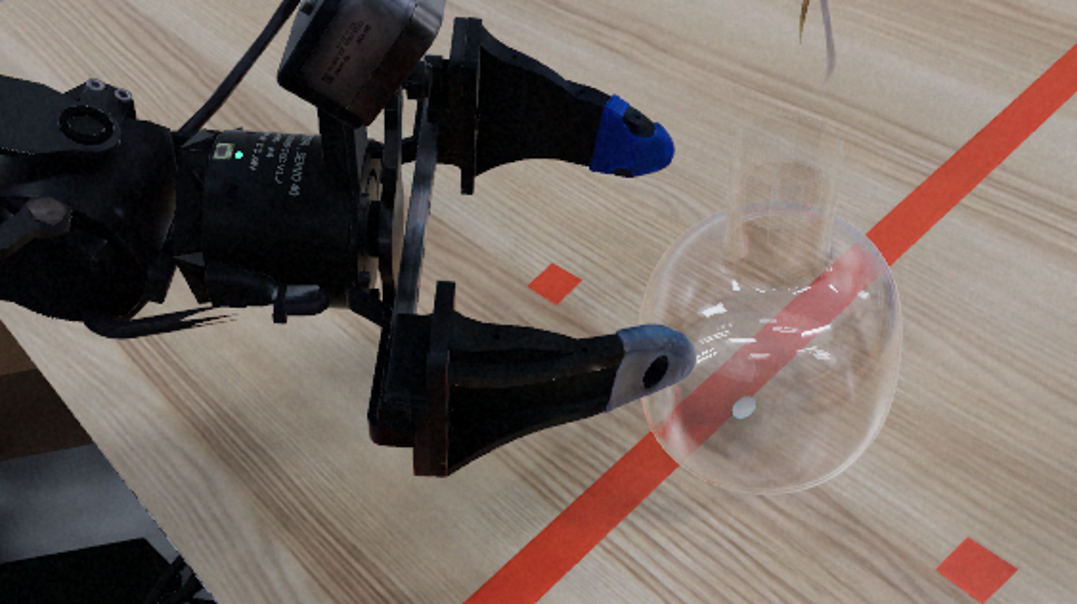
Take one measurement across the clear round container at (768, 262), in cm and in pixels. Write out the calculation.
Actual span ≈ 13.4 cm
Edges: (765, 116), (775, 494)
Span in the image = sqrt((775 - 765)^2 + (494 - 116)^2) = 378 px
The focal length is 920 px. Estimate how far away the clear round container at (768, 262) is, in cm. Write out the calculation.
Depth = focal length * actual span / span in the image = 920 * 13.4 / 378 = 32.6 cm
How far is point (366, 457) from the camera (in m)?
0.401
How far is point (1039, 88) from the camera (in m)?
0.473
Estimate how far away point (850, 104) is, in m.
0.490
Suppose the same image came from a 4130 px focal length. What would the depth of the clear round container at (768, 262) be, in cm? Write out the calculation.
Depth = focal length * actual span / span in the image = 4130 * 13.4 / 378 = 146.4 cm
